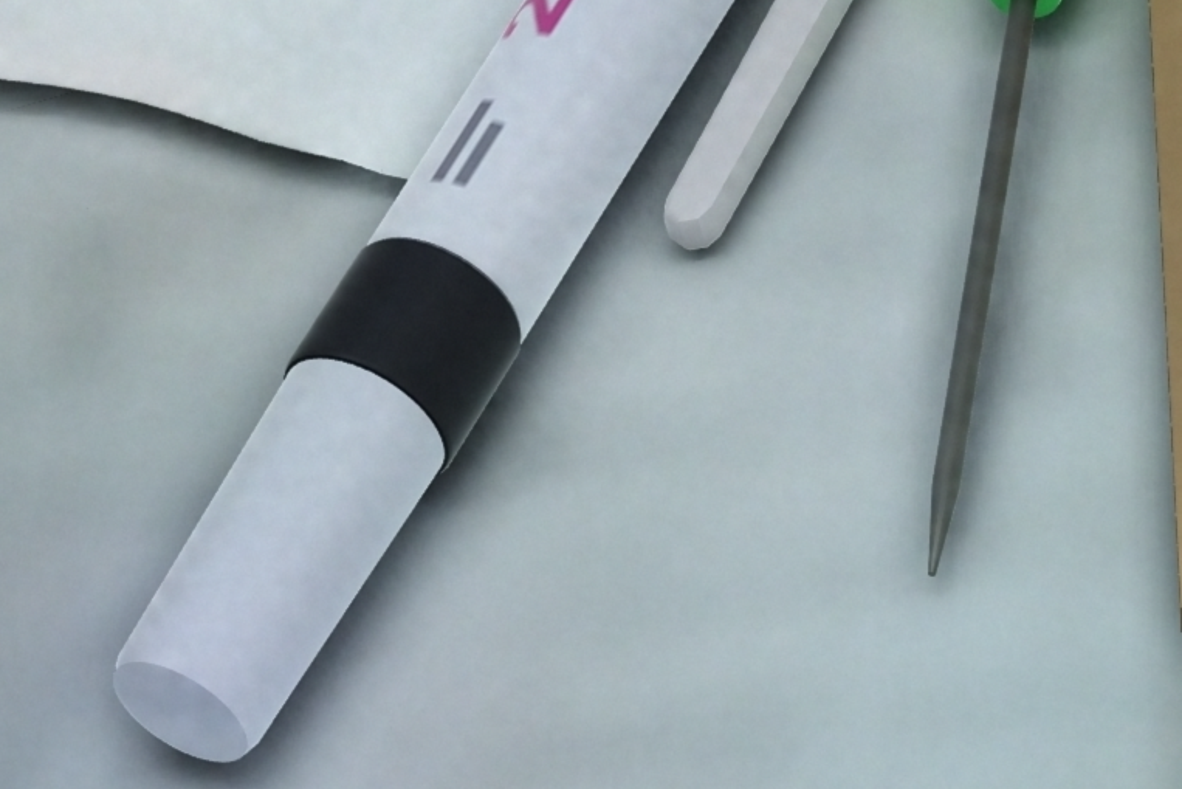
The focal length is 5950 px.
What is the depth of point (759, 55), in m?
0.482
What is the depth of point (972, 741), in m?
0.435
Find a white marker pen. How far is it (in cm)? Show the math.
Location: (448, 264)
Endpoints: (520, 5), (672, 100)
Span in the image = sqrt((672 - 520)^2 + (100 - 5)^2) = 179 px
Physical span ≈ 1.4 cm
Depth = focal length * physical span / span in the image = 5950 * 1.4 / 179 = 46.5 cm
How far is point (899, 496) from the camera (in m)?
0.453
